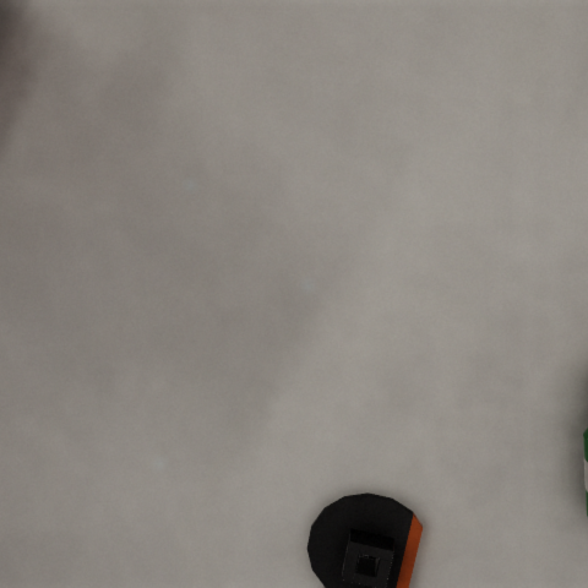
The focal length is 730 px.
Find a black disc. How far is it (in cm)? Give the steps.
Location: (341, 564)
Opposite edges: (308, 540), (420, 540)
Size in the image = 420 − 308 = 112 px
Real size ≈ 5.1 cm
Distance from the camera = focal length × real size / size in the image = 730 × 5.1 / 112 = 33.2 cm
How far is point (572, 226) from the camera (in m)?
0.295
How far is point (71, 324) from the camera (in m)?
0.334
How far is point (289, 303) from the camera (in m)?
0.318
